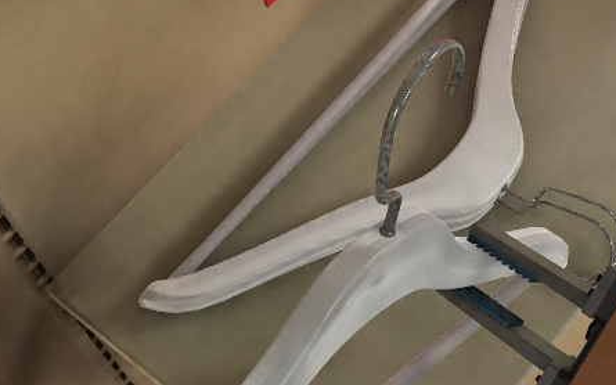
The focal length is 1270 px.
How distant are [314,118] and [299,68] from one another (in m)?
0.05

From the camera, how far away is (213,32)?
3.113 ft

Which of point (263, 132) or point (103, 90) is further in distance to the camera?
point (263, 132)

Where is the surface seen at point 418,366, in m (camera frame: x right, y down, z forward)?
(0.060, 0.093, 0.685)

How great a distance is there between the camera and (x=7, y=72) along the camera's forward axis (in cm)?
79.2

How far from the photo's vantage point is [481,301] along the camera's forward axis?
0.65 metres

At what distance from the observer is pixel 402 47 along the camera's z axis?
1.00 metres

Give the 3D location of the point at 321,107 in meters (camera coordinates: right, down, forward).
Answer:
(0.011, -0.067, 1.000)

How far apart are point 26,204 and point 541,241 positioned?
1.203ft

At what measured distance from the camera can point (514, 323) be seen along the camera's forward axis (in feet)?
2.11

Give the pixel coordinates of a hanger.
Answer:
(332,302)

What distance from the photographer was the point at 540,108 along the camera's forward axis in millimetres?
976

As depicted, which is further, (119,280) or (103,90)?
(119,280)

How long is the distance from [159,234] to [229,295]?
9.1cm

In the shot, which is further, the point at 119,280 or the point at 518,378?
the point at 119,280

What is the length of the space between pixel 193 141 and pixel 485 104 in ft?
0.76

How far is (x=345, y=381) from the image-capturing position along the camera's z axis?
892 millimetres

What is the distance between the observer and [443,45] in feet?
1.61
